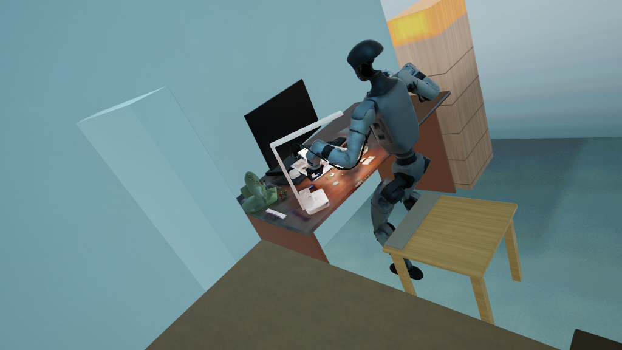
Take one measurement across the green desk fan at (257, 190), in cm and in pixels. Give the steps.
Real size ≈ 16.5 cm
Endpoints: (257, 176), (259, 209)
Apparent size = √((259 - 257)² + (209 - 176)²) = 33 px
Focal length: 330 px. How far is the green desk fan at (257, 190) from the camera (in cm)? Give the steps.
Distance = focal length × real size / apparent size = 330 × 16.5 / 33 = 165.0 cm
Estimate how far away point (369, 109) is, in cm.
127.1
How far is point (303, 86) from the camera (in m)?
1.926
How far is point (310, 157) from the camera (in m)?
1.384
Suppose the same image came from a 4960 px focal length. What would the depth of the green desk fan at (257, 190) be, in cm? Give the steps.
Distance = focal length × real size / apparent size = 4960 × 16.5 / 33 = 2480.0 cm
